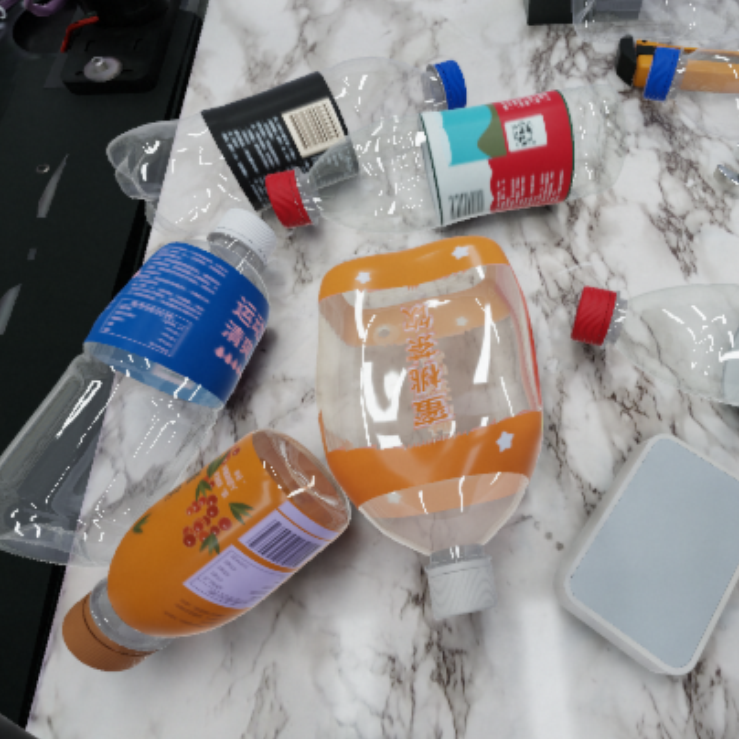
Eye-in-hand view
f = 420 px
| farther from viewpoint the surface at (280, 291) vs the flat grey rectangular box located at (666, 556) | the surface at (280, 291) |
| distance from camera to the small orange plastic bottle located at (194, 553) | 18.6 cm |
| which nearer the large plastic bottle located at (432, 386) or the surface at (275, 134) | the large plastic bottle located at (432, 386) |
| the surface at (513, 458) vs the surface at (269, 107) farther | the surface at (269, 107) |
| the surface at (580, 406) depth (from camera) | 23.0 cm |
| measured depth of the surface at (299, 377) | 29.3 cm |
